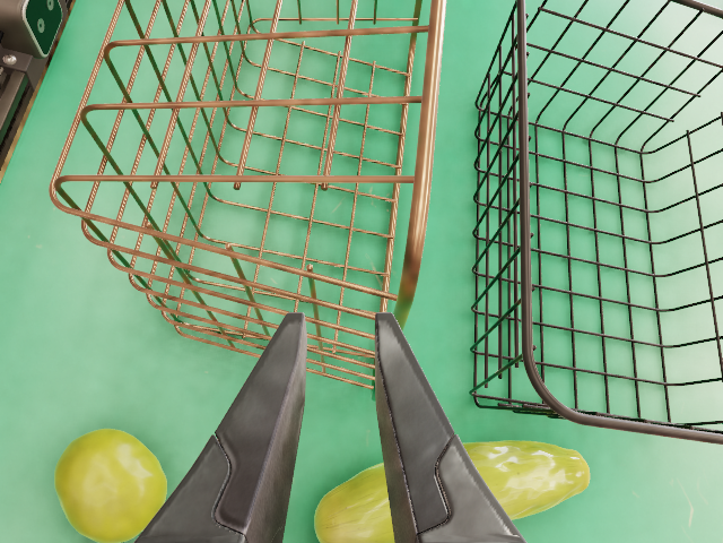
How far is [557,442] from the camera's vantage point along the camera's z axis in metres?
0.38

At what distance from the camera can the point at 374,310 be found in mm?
373

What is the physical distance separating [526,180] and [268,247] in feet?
0.55

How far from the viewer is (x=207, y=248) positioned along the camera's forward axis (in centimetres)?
18.2

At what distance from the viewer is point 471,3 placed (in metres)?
0.49

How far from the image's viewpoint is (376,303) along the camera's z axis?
0.38 metres

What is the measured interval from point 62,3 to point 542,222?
0.37 metres

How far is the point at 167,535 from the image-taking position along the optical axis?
0.08 metres

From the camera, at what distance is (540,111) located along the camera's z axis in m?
0.46

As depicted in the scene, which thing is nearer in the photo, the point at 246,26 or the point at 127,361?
the point at 127,361

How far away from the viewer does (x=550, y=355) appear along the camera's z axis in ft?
1.30

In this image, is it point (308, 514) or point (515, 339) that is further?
point (308, 514)

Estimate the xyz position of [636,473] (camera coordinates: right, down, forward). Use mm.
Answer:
(186, 136, 385)

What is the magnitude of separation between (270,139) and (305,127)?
2.8 centimetres

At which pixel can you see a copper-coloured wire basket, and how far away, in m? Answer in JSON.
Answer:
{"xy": [417, 212], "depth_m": 0.153}

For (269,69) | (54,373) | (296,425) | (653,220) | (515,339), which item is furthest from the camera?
(653,220)

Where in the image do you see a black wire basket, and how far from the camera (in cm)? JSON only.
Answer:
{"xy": [562, 412], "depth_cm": 24.6}

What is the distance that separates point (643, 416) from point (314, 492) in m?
0.24

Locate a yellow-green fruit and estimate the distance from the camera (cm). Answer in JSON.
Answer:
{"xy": [115, 468], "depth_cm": 26.3}

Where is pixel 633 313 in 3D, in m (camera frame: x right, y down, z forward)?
(0.205, 0.032, 0.429)
